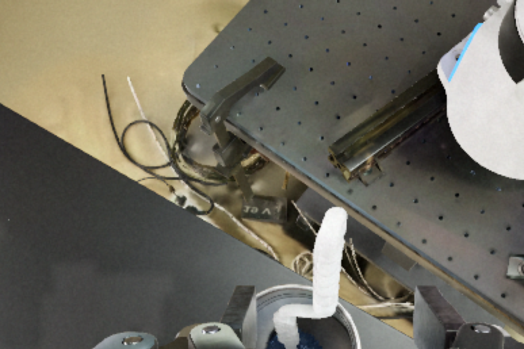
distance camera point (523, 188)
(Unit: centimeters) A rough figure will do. It's roughly 51 cm from the lens.
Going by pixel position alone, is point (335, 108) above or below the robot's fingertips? In the picture, point (335, 108) is above the robot's fingertips.
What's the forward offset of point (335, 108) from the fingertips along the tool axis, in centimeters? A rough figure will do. Something like 39 cm.
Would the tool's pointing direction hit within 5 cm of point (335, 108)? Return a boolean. False
